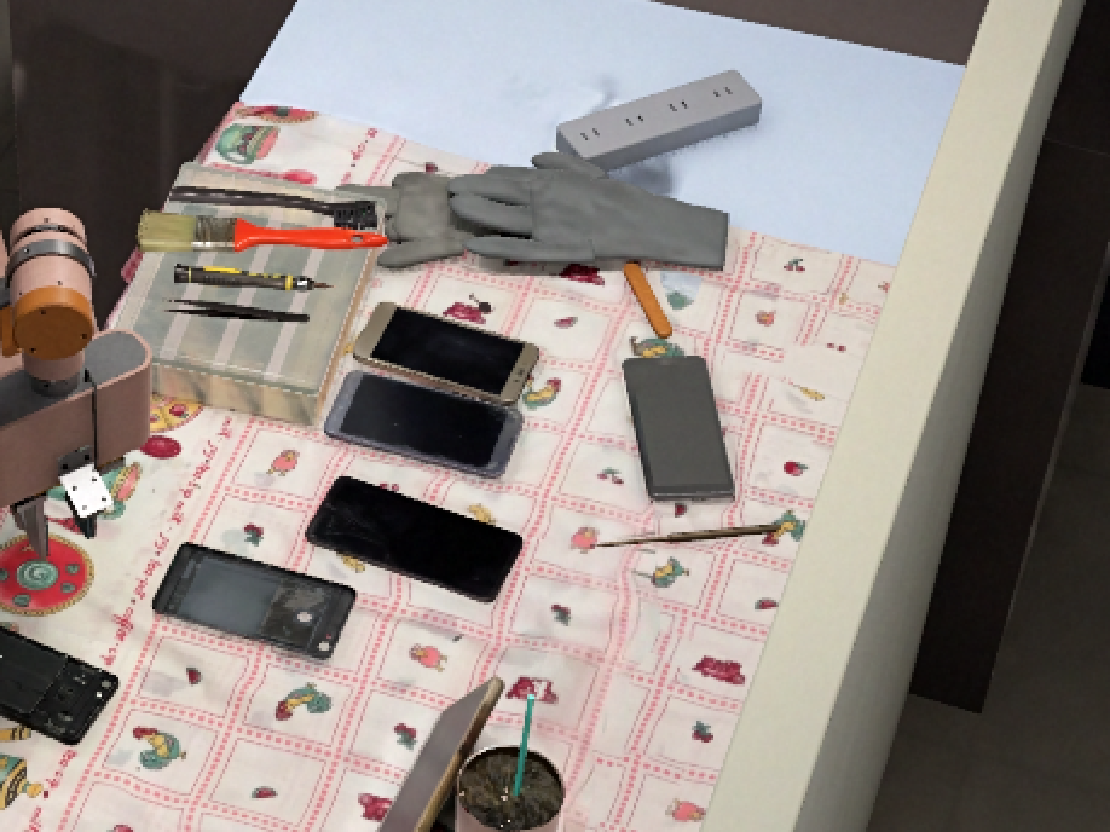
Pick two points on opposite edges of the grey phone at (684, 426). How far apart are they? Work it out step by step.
True span ≈ 7.4 cm
Endpoints: (636, 436), (720, 419)
Span in the image = √((720 − 636)² + (436 − 419)²) = 86 px
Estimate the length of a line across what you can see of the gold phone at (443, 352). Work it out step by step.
True span ≈ 14.8 cm
Endpoints: (364, 328), (529, 378)
Span in the image = √((529 − 364)² + (378 − 328)²) = 172 px
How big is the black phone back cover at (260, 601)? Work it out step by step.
True span ≈ 15.2 cm
Endpoints: (164, 574), (345, 625)
Span in the image = √((345 − 164)² + (625 − 574)²) = 188 px
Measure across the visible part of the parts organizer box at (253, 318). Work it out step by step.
True span ≈ 19.0 cm
Endpoints: (128, 293), (348, 338)
Span in the image = √((348 − 128)² + (338 − 293)²) = 225 px
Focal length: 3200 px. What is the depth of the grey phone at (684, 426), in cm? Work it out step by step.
Depth = focal length × true span / span in the image = 3200 × 7.4 / 86 = 275.3 cm
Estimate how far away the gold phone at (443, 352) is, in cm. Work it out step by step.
Depth = focal length × true span / span in the image = 3200 × 14.8 / 172 = 275.3 cm
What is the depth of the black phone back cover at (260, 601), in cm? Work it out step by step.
Depth = focal length × true span / span in the image = 3200 × 15.2 / 188 = 258.7 cm
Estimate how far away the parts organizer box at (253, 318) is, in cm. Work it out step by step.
Depth = focal length × true span / span in the image = 3200 × 19.0 / 225 = 270.2 cm
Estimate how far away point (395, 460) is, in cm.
264.3
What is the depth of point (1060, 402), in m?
3.129
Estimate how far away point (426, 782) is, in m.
2.345
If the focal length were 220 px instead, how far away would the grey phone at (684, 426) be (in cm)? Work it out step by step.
Depth = focal length × true span / span in the image = 220 × 7.4 / 86 = 18.9 cm
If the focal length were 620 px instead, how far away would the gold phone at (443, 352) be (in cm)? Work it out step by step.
Depth = focal length × true span / span in the image = 620 × 14.8 / 172 = 53.3 cm
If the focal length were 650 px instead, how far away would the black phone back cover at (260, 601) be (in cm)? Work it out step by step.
Depth = focal length × true span / span in the image = 650 × 15.2 / 188 = 52.6 cm
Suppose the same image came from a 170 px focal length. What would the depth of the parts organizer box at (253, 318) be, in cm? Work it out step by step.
Depth = focal length × true span / span in the image = 170 × 19.0 / 225 = 14.4 cm
